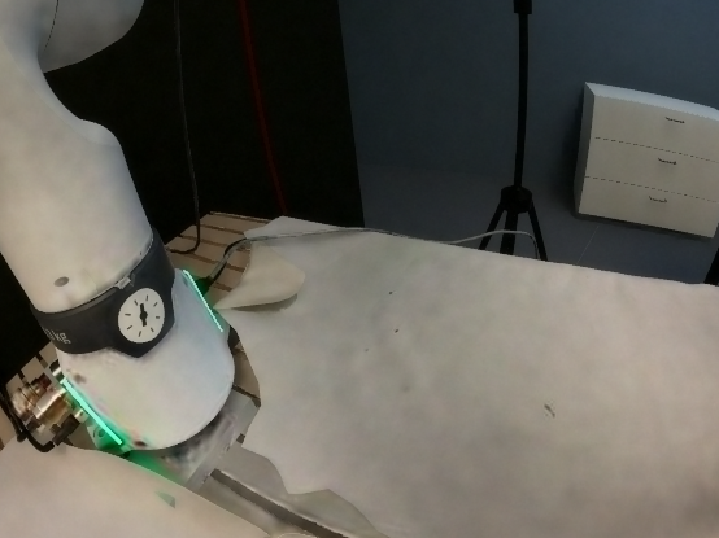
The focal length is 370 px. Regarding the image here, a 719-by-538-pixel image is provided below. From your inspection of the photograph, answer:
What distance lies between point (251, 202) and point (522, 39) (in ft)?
2.243

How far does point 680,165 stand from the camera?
53.16 inches

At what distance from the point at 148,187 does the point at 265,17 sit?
45.8 centimetres

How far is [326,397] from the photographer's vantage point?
316 mm

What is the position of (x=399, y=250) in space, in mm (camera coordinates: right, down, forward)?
(52, -24, 485)

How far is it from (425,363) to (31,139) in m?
0.341

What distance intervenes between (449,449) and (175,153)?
607 millimetres

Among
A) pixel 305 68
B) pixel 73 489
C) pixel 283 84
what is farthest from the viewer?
pixel 305 68

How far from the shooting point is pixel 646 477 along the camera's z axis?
7.72 inches

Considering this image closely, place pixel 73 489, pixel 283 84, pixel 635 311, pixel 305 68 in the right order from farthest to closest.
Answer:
pixel 305 68 > pixel 283 84 > pixel 635 311 > pixel 73 489

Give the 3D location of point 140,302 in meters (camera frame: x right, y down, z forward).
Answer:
(-0.142, 0.024, 0.212)

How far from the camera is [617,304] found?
0.349 metres

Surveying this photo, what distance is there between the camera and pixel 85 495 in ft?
0.737

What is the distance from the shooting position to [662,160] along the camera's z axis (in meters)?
1.393

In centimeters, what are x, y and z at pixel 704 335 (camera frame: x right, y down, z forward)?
(38.0, 8.2, 28.2)

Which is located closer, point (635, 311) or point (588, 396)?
point (588, 396)

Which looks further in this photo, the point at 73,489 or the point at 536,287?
the point at 536,287

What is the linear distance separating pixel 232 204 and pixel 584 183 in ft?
5.824

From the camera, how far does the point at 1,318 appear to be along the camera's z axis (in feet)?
1.109

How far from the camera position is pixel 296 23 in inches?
29.98

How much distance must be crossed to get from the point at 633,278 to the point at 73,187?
0.548 metres

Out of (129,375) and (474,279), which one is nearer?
(129,375)

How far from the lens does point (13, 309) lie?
35.5cm
